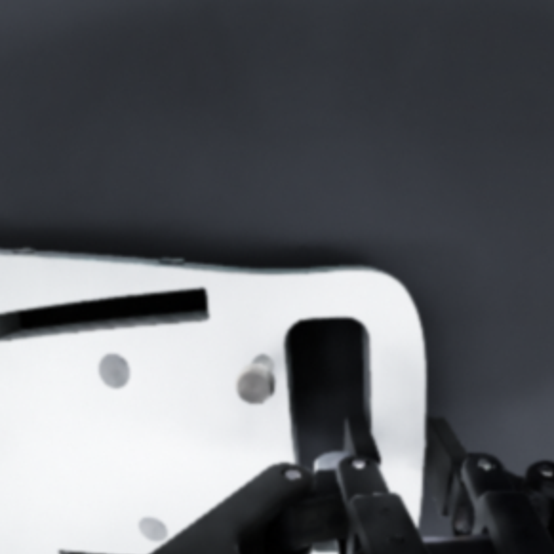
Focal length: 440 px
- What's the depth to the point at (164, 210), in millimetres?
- 169 mm
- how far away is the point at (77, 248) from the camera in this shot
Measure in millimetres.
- 173 mm
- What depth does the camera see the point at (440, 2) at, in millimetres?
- 153 mm
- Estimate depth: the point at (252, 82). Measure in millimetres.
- 162 mm
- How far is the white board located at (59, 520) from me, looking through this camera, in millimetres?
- 162 mm
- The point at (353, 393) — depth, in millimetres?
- 170 mm
